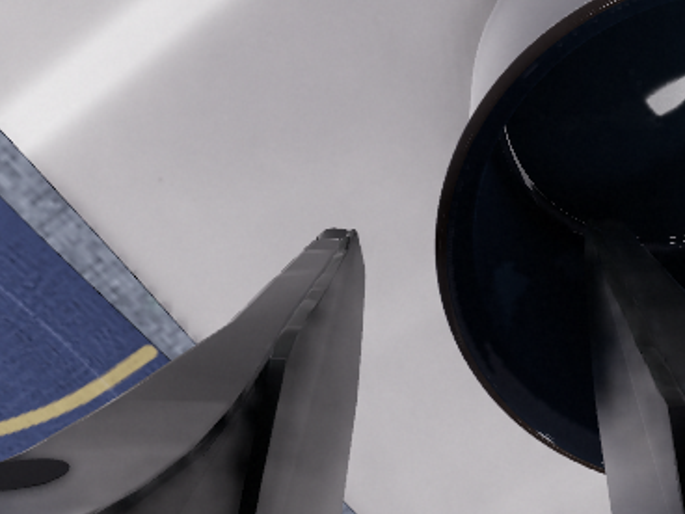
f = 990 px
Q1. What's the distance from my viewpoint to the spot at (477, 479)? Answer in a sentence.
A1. The camera is separated from the spot at (477, 479) by 27.6 cm.

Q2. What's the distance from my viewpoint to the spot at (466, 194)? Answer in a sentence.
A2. The camera is separated from the spot at (466, 194) by 15.0 cm.

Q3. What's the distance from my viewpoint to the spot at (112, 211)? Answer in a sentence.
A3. The camera is separated from the spot at (112, 211) by 25.2 cm.

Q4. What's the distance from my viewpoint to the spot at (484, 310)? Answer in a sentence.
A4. The camera is separated from the spot at (484, 310) by 16.3 cm.

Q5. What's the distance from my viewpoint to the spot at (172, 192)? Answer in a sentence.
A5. The camera is separated from the spot at (172, 192) by 24.8 cm.

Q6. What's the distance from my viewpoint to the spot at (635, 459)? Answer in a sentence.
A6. The camera is separated from the spot at (635, 459) by 10.6 cm.

